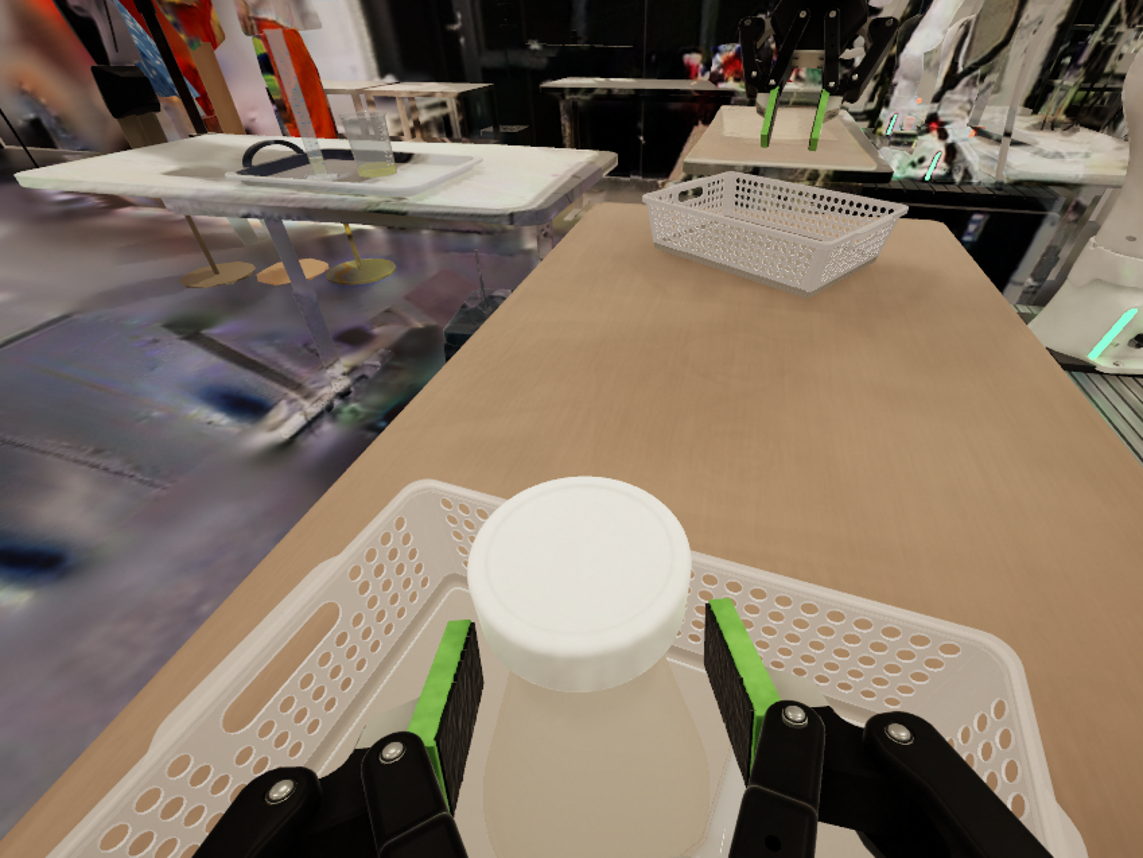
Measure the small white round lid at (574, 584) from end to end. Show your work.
Actual size ≈ 5.0 cm
Endpoints: (468, 584), (689, 584)
Size in pixels = 689 - 468 = 221 px
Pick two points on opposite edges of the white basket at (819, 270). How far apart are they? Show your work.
Actual size ≈ 33.3 cm
Endpoints: (647, 210), (879, 255)
Size in pixels = sqrt((879 - 647)^2 + (255 - 210)^2) = 236 px
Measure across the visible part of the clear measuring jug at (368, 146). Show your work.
Actual size ≈ 14.8 cm
Endpoints: (361, 110), (374, 177)
Size in pixels = sqrt((374 - 361)^2 + (177 - 110)^2) = 68 px
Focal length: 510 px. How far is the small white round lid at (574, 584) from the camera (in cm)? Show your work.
Depth = focal length * actual size / size in pixels = 510 * 5.0 / 221 = 11.5 cm
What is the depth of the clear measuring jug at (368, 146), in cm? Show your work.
Depth = focal length * actual size / size in pixels = 510 * 14.8 / 68 = 111.0 cm
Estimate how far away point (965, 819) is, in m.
0.082
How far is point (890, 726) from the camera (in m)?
0.099
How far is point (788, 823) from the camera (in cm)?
8.0
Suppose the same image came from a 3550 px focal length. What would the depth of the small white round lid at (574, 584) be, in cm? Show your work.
Depth = focal length * actual size / size in pixels = 3550 * 5.0 / 221 = 80.3 cm
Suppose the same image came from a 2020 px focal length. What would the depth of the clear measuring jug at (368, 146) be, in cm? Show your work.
Depth = focal length * actual size / size in pixels = 2020 * 14.8 / 68 = 439.6 cm
